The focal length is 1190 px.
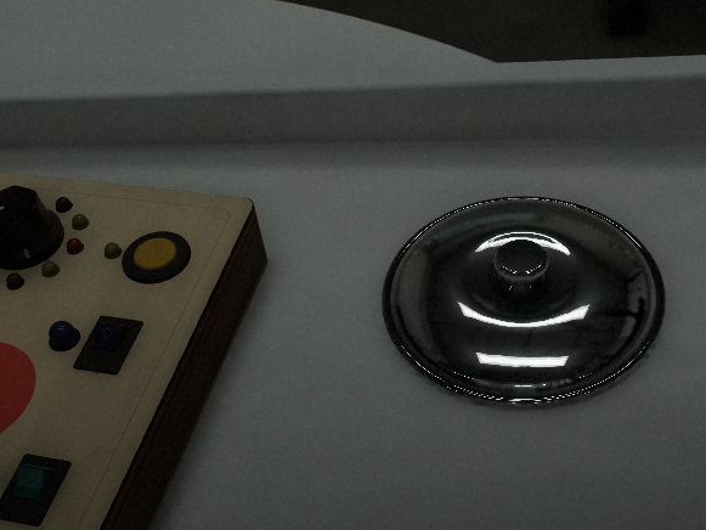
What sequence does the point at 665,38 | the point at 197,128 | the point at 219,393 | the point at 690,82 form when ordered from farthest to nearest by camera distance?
the point at 665,38 → the point at 197,128 → the point at 690,82 → the point at 219,393

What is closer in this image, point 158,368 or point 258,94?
point 158,368

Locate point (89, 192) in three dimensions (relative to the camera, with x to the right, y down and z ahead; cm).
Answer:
(-9.3, -2.6, 42.3)

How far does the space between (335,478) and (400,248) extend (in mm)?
98

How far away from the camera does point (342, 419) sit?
1.235ft

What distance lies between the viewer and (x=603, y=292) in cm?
38.7

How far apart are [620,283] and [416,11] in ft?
4.843

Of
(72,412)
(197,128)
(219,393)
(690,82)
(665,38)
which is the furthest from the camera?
(665,38)

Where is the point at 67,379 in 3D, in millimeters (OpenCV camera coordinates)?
(-87, 35, 363)

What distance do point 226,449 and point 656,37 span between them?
1.455 meters

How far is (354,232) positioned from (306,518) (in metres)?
0.120

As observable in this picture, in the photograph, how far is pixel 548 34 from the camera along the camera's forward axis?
173.2 cm

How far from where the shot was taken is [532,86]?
0.440 m

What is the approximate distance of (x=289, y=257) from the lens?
43.0 cm

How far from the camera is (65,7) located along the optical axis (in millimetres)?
571

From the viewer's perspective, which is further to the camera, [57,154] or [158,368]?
[57,154]

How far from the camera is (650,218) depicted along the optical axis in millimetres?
424

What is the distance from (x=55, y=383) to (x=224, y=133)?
14.5cm

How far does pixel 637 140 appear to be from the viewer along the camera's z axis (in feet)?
1.476

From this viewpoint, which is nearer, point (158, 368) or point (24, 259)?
point (158, 368)

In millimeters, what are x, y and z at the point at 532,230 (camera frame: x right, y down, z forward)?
(62, -12, 409)

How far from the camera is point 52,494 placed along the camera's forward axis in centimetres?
33.3

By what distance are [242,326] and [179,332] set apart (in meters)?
0.041
